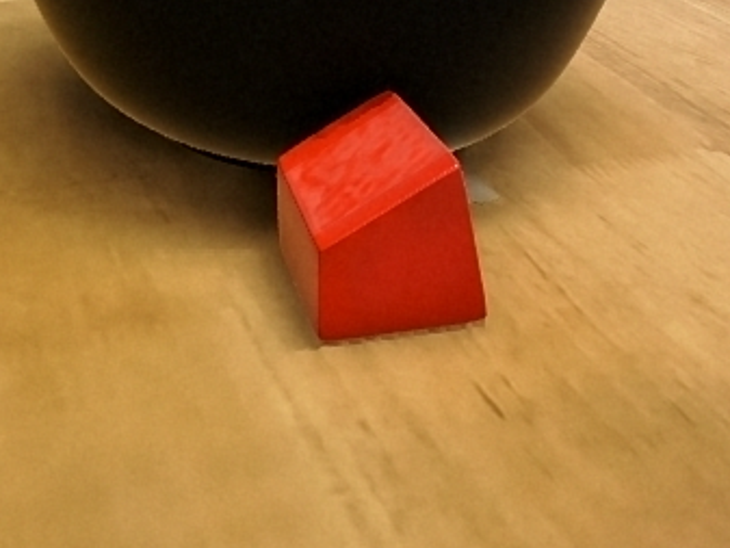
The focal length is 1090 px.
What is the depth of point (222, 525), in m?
0.179
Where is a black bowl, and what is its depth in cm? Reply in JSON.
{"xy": [209, 37], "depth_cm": 23.7}
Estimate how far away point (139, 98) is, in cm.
26.3
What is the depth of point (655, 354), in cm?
22.9
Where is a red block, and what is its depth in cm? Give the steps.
Pixel: (408, 265)
Opposite edges: (354, 110), (394, 333)
Apparent size = sqrt((394 - 354)^2 + (333 - 110)^2) = 227 px
Actual size ≈ 5.0 cm
Distance from the camera = focal length * actual size / apparent size = 1090 * 5.0 / 227 = 24.0 cm
